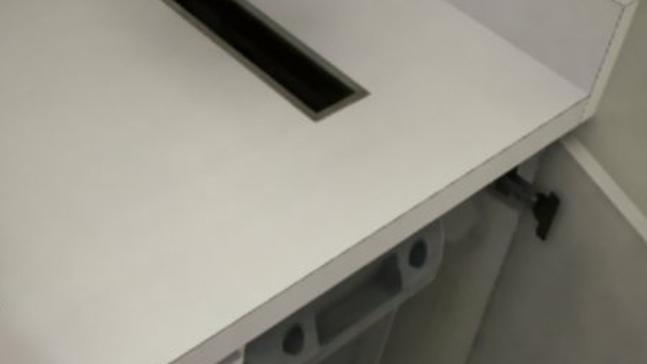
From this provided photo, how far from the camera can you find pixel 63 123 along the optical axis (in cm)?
90.0

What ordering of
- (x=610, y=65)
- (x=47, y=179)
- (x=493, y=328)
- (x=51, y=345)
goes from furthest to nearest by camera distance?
1. (x=493, y=328)
2. (x=610, y=65)
3. (x=47, y=179)
4. (x=51, y=345)

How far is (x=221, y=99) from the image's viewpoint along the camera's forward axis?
0.949 meters

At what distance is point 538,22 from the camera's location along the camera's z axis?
1029 millimetres

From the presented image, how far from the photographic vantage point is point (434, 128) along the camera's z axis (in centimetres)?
95.5

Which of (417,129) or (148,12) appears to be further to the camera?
(148,12)

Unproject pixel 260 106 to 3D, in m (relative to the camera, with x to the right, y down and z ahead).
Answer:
(-0.057, -0.068, 0.948)

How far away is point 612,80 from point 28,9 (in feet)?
1.868

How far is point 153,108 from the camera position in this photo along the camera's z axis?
0.929m

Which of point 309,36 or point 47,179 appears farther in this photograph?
point 309,36

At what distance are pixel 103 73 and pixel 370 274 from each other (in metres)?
0.324

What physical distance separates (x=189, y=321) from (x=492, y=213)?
1.647 feet

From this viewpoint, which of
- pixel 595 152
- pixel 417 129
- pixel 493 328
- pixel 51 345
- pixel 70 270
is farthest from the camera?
pixel 493 328

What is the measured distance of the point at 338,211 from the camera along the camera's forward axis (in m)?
0.864

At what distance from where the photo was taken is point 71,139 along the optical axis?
0.887m

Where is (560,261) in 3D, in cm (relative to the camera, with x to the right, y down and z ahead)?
(24.5, 8.3, 109.1)

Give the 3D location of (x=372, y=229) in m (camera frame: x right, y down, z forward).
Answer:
(0.039, 0.039, 0.853)

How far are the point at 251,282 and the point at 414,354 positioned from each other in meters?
0.647

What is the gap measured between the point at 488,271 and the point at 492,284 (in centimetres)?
1.7

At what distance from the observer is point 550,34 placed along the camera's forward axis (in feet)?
3.360

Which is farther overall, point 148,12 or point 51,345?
point 148,12

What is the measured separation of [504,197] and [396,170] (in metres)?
0.274

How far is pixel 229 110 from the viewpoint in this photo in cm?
93.9
